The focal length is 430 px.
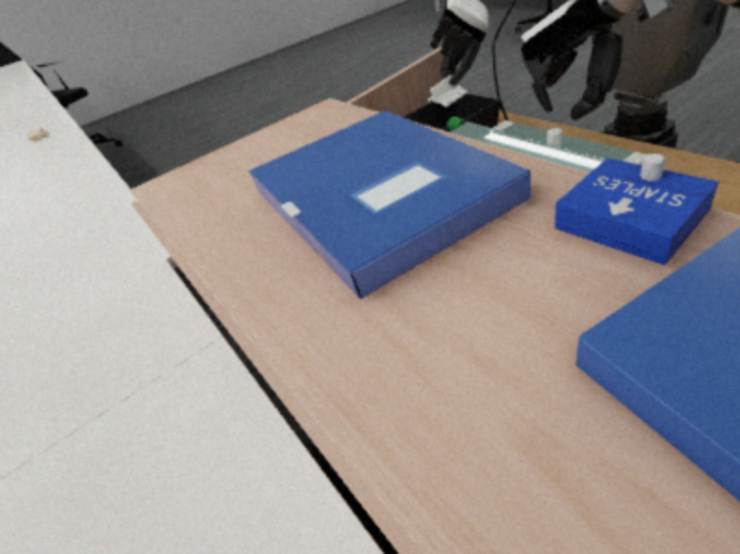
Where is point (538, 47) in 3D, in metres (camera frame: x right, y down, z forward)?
(0.229, -0.302, 0.563)

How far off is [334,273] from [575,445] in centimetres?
29.7

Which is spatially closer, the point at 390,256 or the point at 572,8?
the point at 390,256

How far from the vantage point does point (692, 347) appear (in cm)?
24.9

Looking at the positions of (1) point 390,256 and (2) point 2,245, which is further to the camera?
(2) point 2,245

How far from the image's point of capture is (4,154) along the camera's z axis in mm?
1773

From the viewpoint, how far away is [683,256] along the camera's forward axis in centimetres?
35.2

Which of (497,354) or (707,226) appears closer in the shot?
(497,354)

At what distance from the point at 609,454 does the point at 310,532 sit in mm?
293

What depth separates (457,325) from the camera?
37.0 cm

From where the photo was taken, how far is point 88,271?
3.067 feet

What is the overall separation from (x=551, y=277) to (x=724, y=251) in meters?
0.134

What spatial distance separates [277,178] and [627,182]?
42.6 centimetres

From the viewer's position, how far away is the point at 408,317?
0.394 meters

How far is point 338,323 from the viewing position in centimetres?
41.5

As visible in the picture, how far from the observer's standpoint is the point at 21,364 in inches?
29.75

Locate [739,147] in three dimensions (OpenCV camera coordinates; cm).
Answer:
(178.5, -62.2, 187.2)
